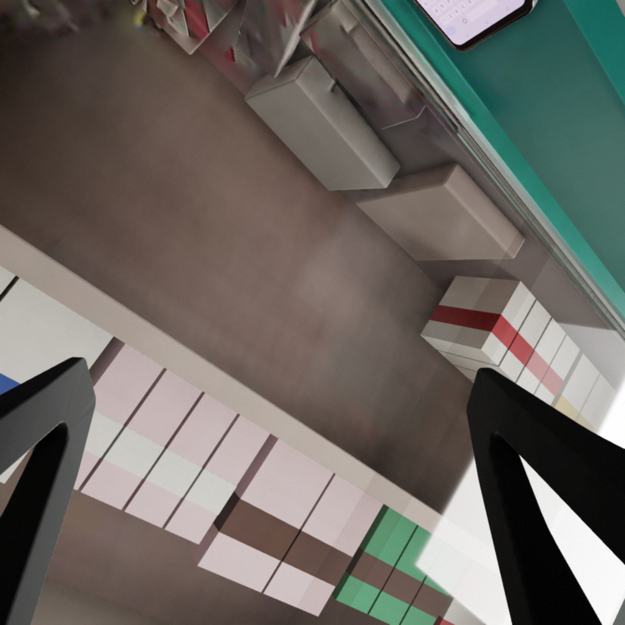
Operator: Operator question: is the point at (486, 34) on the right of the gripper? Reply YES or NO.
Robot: YES
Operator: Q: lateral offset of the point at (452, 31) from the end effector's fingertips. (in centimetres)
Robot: 11.6 cm to the right
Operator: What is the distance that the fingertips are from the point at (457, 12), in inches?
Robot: 13.7 in
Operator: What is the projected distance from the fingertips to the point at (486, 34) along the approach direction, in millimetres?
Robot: 318 mm
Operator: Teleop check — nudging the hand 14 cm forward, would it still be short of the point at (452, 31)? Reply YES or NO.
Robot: YES
